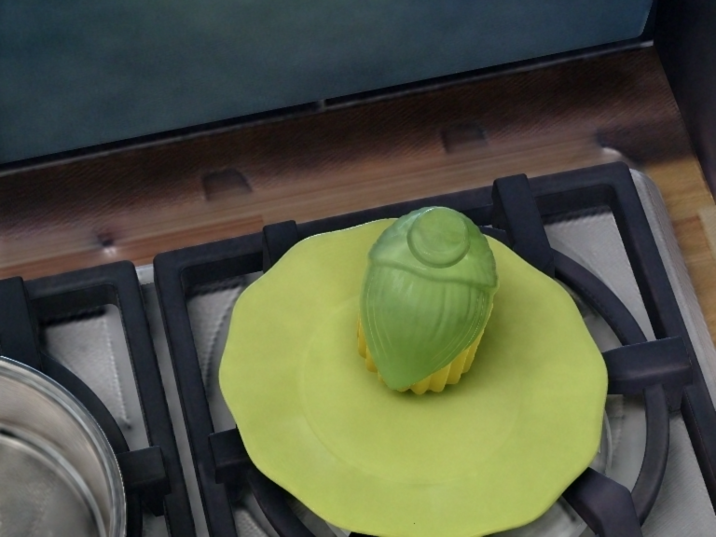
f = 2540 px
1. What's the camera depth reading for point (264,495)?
65.3 cm, roughly.
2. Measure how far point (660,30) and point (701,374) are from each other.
Around 12.2 cm, point to point.
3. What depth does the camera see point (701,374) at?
The depth is 67.4 cm.
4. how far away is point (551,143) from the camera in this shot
Looks like 74.1 cm.
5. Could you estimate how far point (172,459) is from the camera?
66.3 cm or so.
